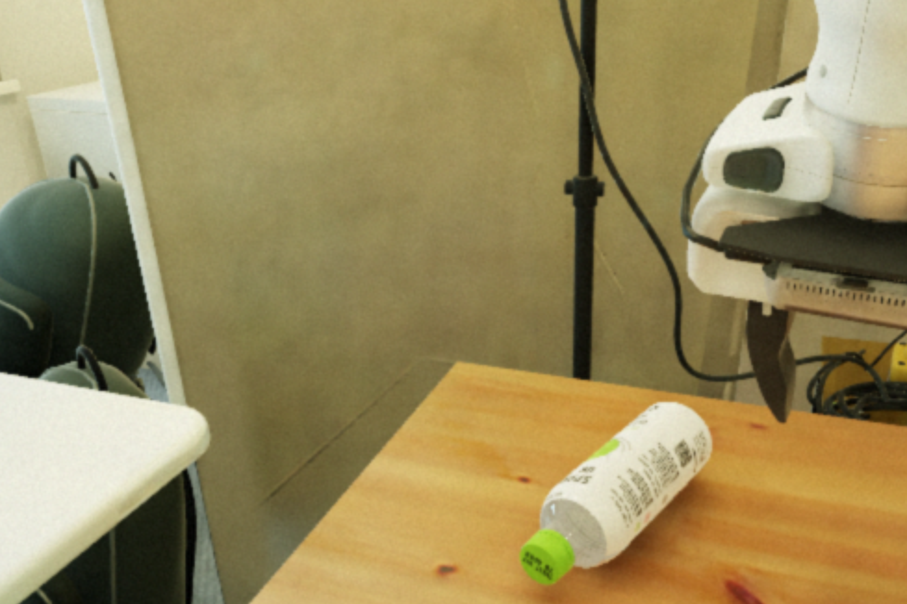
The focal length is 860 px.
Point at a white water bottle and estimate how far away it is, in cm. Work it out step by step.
Pixel: (625, 493)
Edges: (597, 451), (659, 513)
Apparent span = sqrt((659 - 597)^2 + (513 - 451)^2) = 88 px
Actual span: about 6.0 cm
Depth = focal length * actual span / apparent span = 860 * 6.0 / 88 = 58.6 cm
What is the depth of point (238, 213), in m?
1.050
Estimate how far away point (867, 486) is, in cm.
65.7
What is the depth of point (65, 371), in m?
1.227
